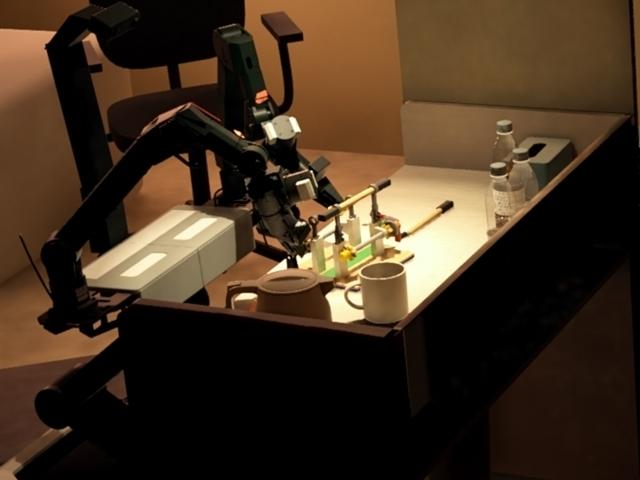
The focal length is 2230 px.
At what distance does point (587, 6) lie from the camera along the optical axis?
471.1 centimetres

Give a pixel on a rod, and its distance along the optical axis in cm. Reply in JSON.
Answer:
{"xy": [448, 203], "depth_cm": 473.6}

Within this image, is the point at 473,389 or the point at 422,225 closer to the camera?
the point at 473,389

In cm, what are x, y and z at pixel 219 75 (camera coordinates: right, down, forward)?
(-21.4, -35.1, 475.6)

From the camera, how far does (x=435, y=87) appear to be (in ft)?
16.243

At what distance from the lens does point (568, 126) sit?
481.3cm

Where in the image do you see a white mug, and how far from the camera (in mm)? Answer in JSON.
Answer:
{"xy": [392, 277], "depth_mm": 4166}

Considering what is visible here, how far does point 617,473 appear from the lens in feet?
16.654

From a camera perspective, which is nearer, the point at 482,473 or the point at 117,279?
the point at 117,279

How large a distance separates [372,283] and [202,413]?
42.4 cm

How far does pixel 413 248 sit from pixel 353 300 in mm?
277

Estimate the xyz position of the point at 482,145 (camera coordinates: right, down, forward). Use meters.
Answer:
(0.360, -0.209, 4.928)

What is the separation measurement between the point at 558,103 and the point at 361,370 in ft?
4.070

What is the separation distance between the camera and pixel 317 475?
3917 millimetres

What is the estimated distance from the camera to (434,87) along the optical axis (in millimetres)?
4951

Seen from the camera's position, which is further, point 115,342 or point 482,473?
point 482,473

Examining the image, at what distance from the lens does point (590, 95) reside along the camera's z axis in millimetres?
4785

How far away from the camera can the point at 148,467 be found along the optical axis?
161.25 inches

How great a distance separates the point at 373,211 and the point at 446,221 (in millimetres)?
268
